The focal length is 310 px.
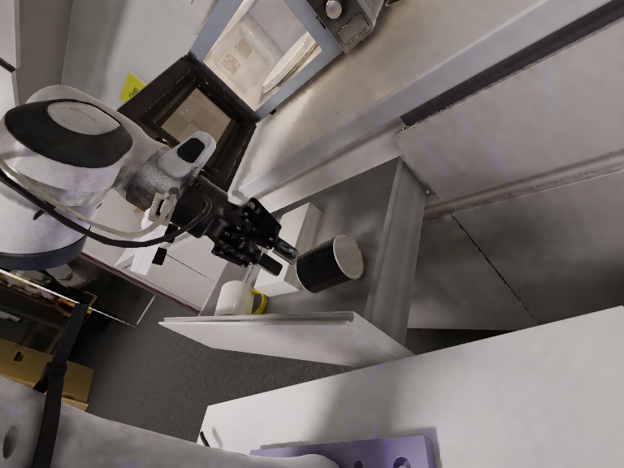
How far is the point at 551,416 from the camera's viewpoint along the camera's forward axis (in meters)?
0.225

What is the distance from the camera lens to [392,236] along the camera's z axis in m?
0.447

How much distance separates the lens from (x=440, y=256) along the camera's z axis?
65.3 cm

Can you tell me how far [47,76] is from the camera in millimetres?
1272

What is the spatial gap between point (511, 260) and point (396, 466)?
47.7 centimetres

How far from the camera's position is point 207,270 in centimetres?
121.5

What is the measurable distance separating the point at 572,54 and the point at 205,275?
1.257 metres

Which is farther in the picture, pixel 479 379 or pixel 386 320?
pixel 386 320

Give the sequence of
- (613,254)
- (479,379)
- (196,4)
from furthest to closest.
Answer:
(196,4) → (613,254) → (479,379)

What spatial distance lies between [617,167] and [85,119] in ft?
2.062

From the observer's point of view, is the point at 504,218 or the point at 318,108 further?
the point at 318,108

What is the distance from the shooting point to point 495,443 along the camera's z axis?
0.785ft

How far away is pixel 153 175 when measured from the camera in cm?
36.2

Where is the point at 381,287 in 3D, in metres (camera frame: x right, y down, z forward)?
(0.092, 0.070, 0.403)

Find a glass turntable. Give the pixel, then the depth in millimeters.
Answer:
(269, 89), 789 millimeters

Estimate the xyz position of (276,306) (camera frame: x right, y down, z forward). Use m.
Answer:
(-0.077, 0.159, 0.669)

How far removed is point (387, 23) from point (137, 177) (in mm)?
534

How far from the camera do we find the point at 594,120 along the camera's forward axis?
34.7 cm

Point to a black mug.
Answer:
[340, 255]
